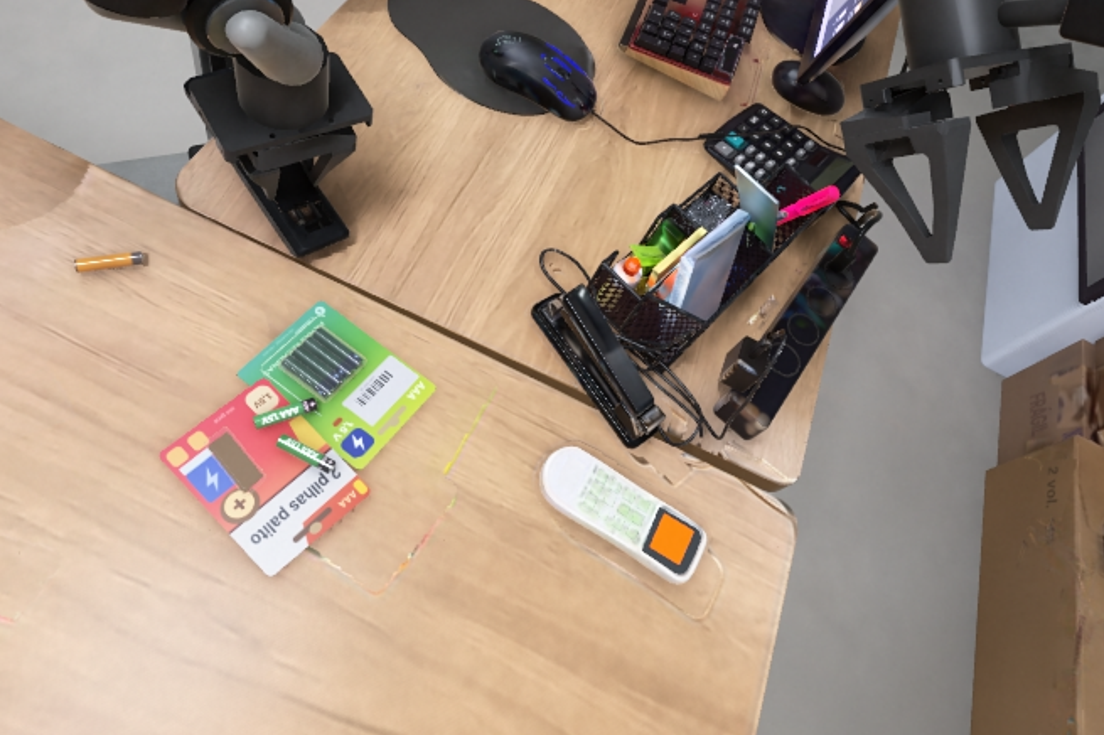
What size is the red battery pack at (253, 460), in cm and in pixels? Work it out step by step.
Real span: about 12.1 cm
Opposite edges: (211, 414), (321, 535)
Span in the image = sqrt((321 - 211)^2 + (535 - 414)^2) = 164 px
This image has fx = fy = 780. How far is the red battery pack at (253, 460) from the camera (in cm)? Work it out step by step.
Depth = focal length * real span / span in the image = 780 * 12.1 / 164 = 57.5 cm
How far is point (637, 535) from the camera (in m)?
0.616
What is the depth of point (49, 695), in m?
0.470
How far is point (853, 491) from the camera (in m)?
1.596
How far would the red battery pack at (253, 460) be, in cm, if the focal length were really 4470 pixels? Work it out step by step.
Depth = focal length * real span / span in the image = 4470 * 12.1 / 164 = 329.8 cm
